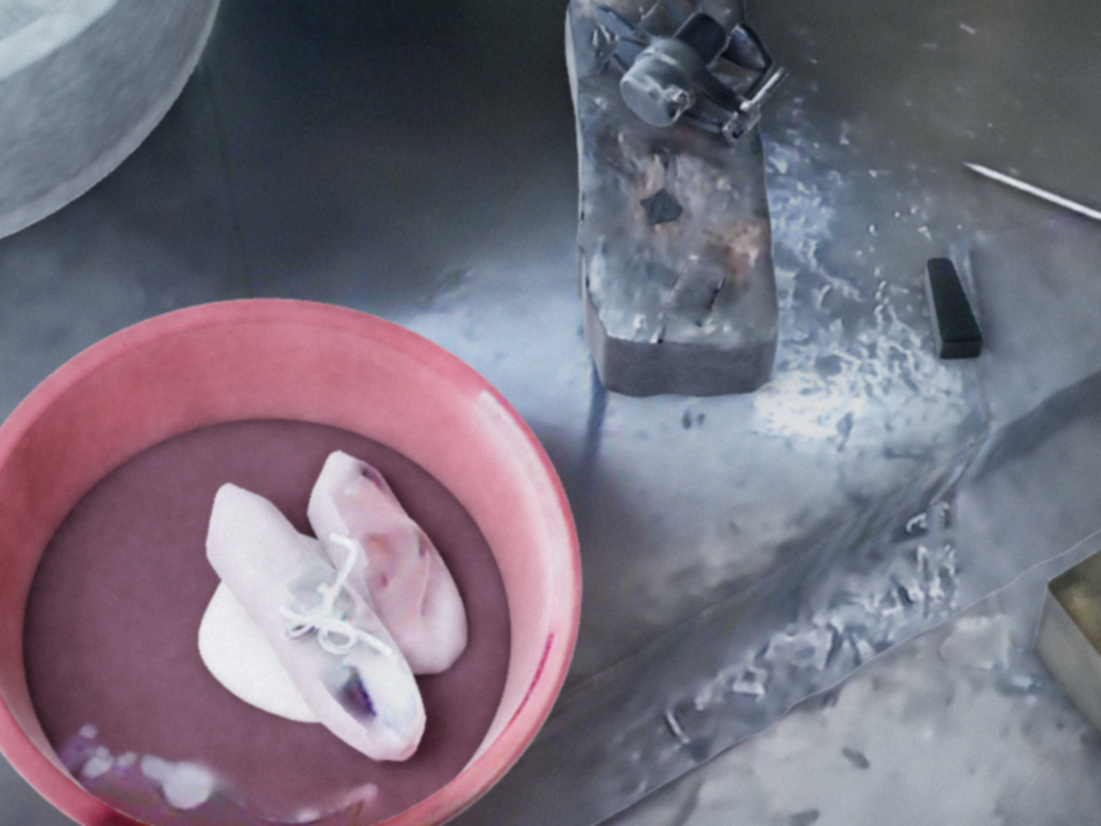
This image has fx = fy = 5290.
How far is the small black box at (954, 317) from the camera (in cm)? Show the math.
Physical size ≈ 9.3 cm
Edges: (943, 257), (962, 358)
Size in pixels = √((962 - 943)² + (358 - 257)²) = 103 px
Depth = focal length · physical size / size in pixels = 5290 · 9.3 / 103 = 477.6 cm
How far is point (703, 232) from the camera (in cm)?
467.3
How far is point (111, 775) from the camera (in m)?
4.509
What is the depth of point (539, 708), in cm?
440.7
